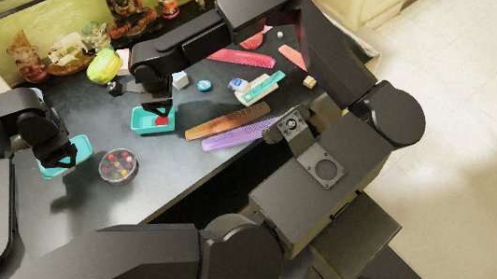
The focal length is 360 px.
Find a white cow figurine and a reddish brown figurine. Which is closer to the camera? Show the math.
White cow figurine: pixel (63, 56), depth ≈ 104.4 cm
Reddish brown figurine: pixel (19, 42), depth ≈ 94.9 cm
Comparison: 94.9 < 104.4
Closer: reddish brown figurine
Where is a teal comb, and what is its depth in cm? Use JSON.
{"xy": [276, 76], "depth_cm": 104.8}
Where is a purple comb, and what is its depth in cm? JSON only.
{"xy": [248, 137], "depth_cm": 92.5}
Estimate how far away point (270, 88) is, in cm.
102.4
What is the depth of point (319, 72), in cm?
76.3
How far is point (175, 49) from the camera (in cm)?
73.9
